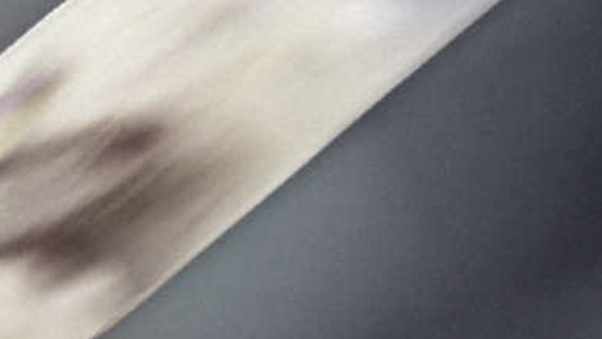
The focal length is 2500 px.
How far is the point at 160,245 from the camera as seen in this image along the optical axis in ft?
2.939

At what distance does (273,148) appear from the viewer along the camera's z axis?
916 millimetres

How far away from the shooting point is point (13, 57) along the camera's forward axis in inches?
37.21

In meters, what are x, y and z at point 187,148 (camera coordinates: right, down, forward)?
(-0.042, -0.008, 0.918)

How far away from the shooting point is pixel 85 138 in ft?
3.013

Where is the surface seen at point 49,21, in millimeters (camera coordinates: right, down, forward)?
(-96, -57, 955)

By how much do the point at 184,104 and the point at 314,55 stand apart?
5.3cm

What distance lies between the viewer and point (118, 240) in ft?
2.946

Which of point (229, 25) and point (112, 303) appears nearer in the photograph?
point (112, 303)

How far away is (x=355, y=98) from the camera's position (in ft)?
3.037

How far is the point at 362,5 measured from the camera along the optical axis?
3.116 feet

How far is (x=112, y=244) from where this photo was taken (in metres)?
0.897

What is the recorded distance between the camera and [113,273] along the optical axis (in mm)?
890

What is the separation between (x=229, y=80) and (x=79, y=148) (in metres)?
0.062

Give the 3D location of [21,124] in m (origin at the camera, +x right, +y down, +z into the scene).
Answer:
(-0.103, -0.016, 0.921)

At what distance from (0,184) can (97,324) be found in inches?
2.69

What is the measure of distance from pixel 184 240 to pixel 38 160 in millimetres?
63

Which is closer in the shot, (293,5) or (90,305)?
(90,305)

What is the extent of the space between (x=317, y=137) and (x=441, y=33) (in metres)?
0.065

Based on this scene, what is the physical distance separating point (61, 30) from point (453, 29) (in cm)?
14.8

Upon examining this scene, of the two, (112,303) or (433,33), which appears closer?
(112,303)
